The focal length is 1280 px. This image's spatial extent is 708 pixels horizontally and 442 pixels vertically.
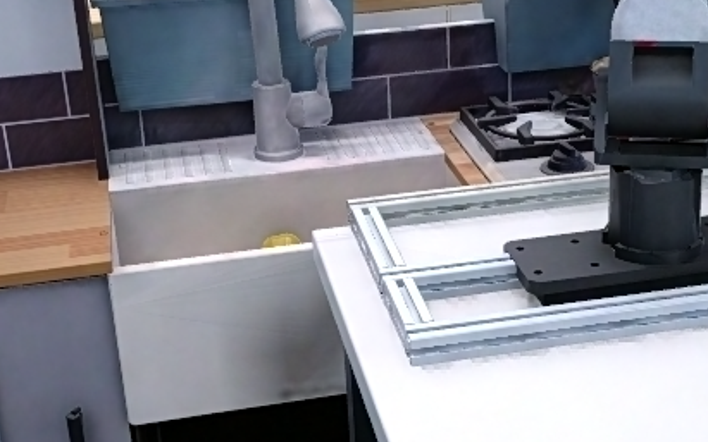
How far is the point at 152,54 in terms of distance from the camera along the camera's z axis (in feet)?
4.049

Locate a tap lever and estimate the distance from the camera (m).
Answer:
(317,104), 1.241 m

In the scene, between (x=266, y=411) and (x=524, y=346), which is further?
(x=266, y=411)

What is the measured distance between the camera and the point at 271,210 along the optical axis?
4.061 feet

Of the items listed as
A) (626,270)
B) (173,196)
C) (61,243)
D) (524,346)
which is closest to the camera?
(524,346)

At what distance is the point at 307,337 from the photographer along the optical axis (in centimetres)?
111.6

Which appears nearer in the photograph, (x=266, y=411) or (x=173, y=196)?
(x=173, y=196)

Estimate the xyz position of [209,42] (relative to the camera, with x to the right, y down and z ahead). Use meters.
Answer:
(-0.140, -0.173, 1.239)

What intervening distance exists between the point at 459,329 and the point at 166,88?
56.4cm

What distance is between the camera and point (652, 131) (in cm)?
84.7

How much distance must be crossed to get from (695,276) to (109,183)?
58.9 centimetres

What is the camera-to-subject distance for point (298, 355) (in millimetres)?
1121

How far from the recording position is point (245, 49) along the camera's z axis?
124.9cm

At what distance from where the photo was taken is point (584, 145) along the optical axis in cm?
118.9

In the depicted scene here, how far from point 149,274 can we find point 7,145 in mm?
277

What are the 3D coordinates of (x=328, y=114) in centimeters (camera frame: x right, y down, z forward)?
(-2.5, -10.4, 124.6)

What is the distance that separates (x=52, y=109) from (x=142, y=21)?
126 mm

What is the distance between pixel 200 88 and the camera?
1.260 m
